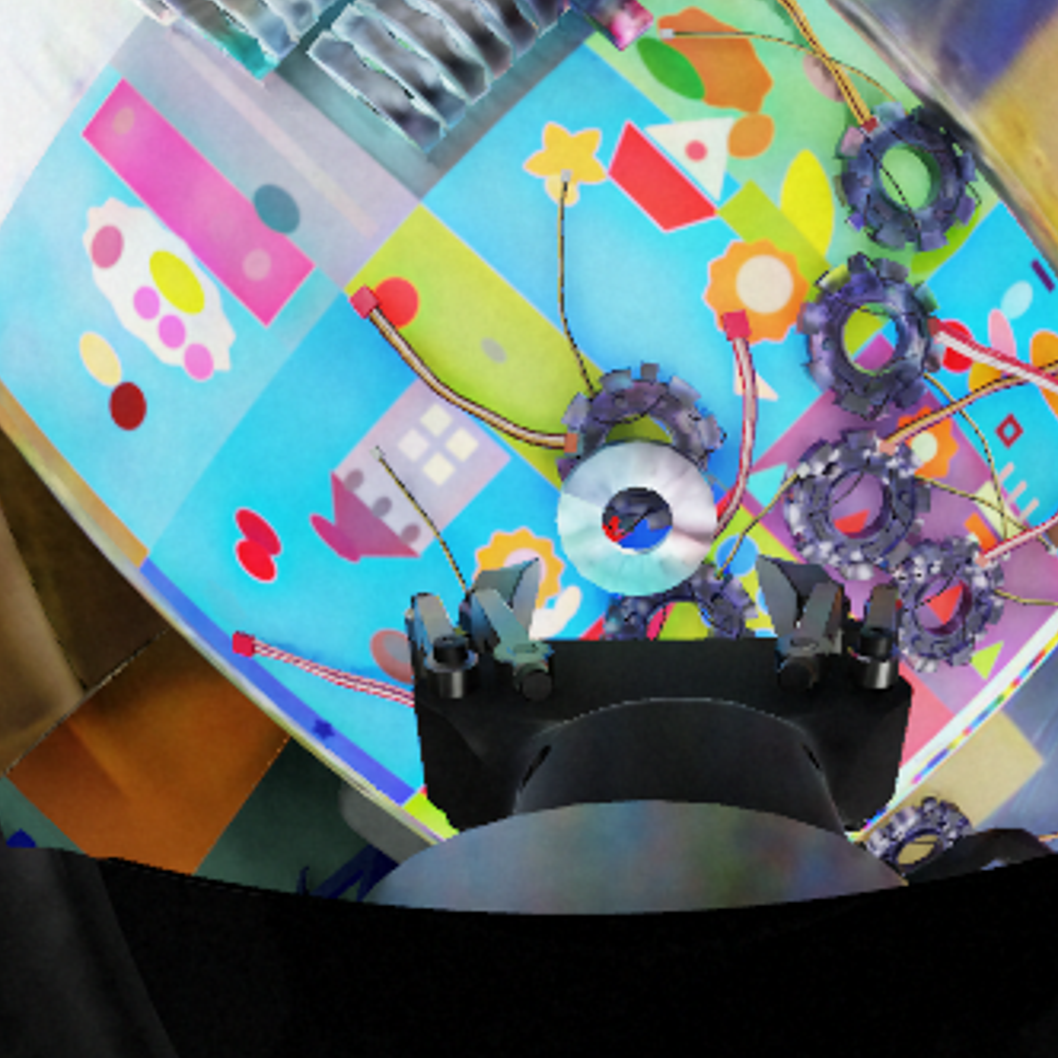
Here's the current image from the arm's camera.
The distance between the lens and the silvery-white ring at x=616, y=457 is 10.4 inches.
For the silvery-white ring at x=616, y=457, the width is 2.3 inches.
